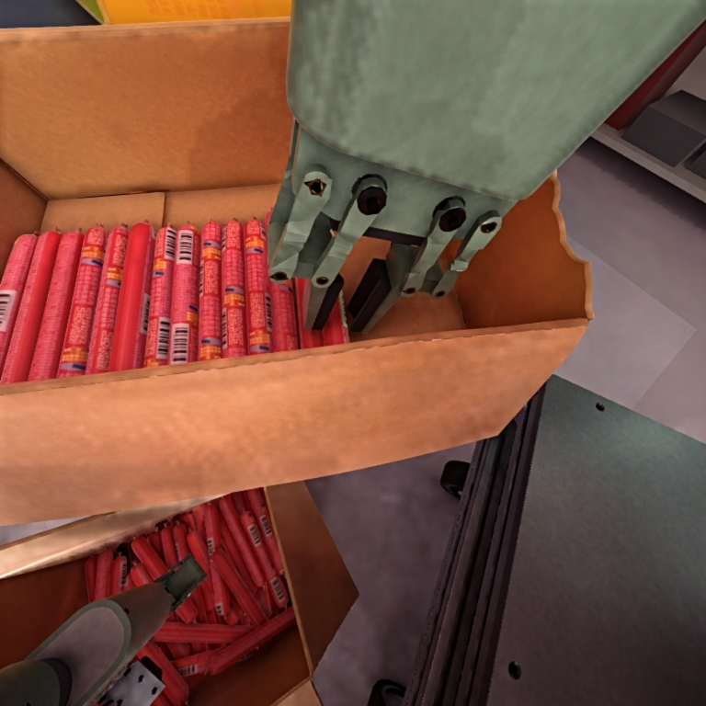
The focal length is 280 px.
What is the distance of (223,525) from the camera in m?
0.432

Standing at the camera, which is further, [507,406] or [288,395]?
[507,406]

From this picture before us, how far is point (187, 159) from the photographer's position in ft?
0.745

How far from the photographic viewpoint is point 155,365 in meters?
0.184

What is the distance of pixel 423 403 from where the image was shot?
13.4 cm

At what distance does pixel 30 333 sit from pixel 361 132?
0.254m

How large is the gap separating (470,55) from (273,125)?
0.204 m

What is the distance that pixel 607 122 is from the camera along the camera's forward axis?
116.5cm

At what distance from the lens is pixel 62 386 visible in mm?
101

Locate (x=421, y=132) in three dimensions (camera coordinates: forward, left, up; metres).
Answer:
(0.076, -0.019, 0.060)

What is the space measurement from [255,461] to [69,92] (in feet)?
0.873

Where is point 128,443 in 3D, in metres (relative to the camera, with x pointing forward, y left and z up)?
(0.124, 0.101, -0.041)

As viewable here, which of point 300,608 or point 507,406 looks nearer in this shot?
point 507,406

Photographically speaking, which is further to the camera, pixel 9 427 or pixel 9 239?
pixel 9 239

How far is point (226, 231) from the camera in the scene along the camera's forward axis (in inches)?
8.57

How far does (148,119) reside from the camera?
200 mm

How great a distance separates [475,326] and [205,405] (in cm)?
17.7
